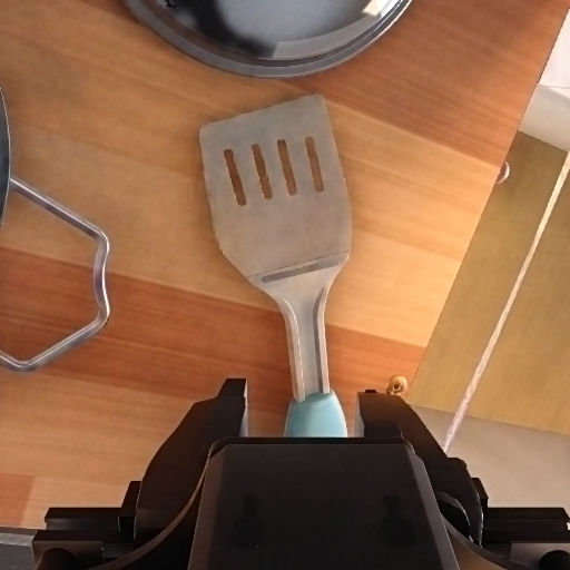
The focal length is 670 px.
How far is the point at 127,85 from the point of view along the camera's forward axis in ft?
0.509

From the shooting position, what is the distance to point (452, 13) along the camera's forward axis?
176 mm

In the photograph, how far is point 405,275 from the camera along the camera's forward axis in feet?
0.647

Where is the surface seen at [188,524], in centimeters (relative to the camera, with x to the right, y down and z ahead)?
(-1.4, 3.4, 9.6)

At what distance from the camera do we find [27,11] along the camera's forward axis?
0.472ft

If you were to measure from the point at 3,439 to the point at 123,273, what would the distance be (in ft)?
0.174

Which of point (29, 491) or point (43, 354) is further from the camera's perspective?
point (29, 491)

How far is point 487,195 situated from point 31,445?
0.477 ft

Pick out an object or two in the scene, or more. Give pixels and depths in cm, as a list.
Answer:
- slotted metal spatula [292,261]: 16.5 cm
- silver metal pan [8,182]: 12.6 cm

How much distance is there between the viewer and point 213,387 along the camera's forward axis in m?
0.188

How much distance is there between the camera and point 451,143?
0.188m

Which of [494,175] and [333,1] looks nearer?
[333,1]

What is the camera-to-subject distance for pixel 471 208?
0.198 meters

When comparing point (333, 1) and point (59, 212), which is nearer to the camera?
point (59, 212)

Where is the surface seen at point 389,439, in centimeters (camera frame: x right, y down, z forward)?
(1.5, 2.2, 9.4)

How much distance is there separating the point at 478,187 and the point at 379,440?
0.122 m

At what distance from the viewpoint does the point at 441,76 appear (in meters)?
0.181

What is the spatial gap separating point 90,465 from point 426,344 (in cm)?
10.5
